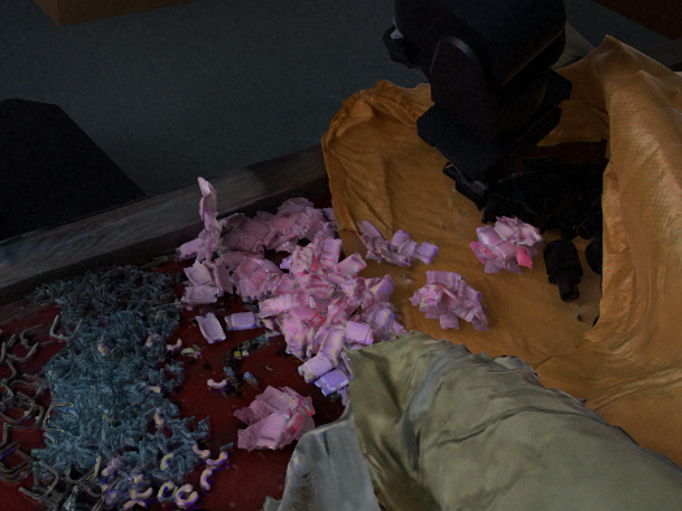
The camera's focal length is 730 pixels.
(1) Camera-to-spot at pixel [493, 288] range (inches)?
Solution: 22.4
(2) How far do you reckon the spot at pixel [526, 135] is from the spot at pixel [411, 345] (inches)?
Solution: 9.1
(3) Let me know the depth of the spot at pixel [591, 272]. In inches, please.
Solution: 23.7
(4) Is the spot at pixel [423, 314] less than 30 inches from the camera? Answer yes or no.
Solution: yes
